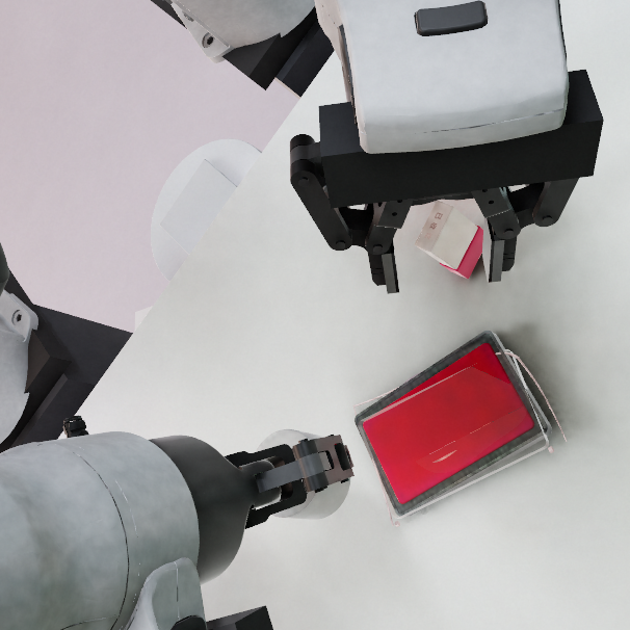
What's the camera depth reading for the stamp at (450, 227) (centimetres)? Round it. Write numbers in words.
fifty-four centimetres
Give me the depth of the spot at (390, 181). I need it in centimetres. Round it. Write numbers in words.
twenty-seven centimetres
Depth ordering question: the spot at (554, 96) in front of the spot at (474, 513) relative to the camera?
yes
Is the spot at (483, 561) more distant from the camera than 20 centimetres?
yes
